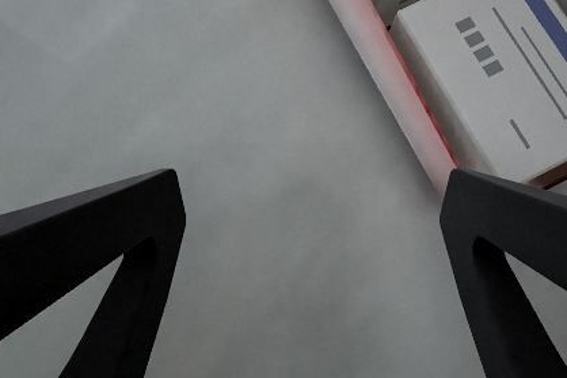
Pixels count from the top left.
Prompt: Tell me the up/down offset of the spot at [505, 10] relative to the end effector's line of sight in the wrist image. A rough figure will do.
Response: 3 cm up

Prompt: Where along the depth axis is the spot at [417, 7], counting from the camera? A rough figure will do.
Response: 9 cm

Prompt: If the end effector travels 1.5 cm straight along where it's pointed, does it stop short of the spot at [505, 10]? True or false?
Response: true

Prompt: you need to point at the spot at [417, 7] - up or down in your camera picture?
Response: up

Prompt: Should the jaws be shifted right to match up with the spot at [505, 10]? True or false?
Response: true

Prompt: I'm aiming for the spot at [417, 7]: left or right from here?
Response: right

